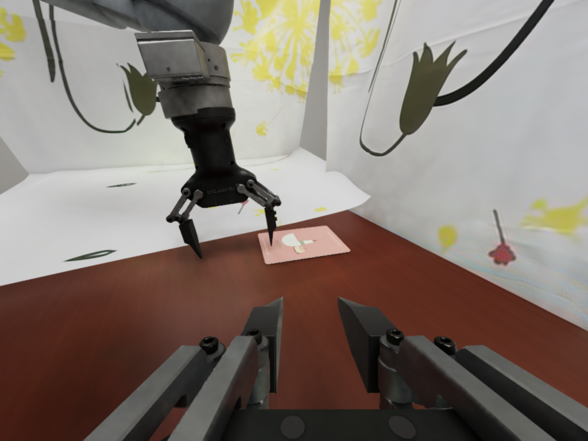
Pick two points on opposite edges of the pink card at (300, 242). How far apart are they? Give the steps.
Real size ~ 13.3 cm
Endpoints: (261, 249), (338, 237)
Size in the image = sqrt((338 - 261)**2 + (249 - 237)**2) = 78 px
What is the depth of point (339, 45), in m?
0.408
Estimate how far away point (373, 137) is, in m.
0.390
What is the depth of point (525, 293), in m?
0.252
